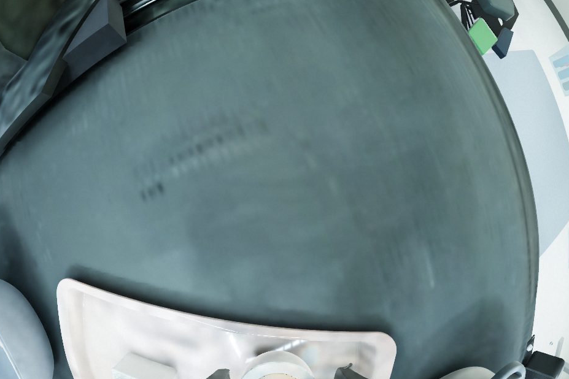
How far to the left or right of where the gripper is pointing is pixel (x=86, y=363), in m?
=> left by 0.147 meters
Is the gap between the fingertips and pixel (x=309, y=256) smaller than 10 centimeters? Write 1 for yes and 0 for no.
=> 1
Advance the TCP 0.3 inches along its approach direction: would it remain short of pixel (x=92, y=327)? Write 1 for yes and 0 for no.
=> 1
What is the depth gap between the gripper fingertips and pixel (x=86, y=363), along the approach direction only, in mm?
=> 17 millimeters
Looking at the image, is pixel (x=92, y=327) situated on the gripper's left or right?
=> left
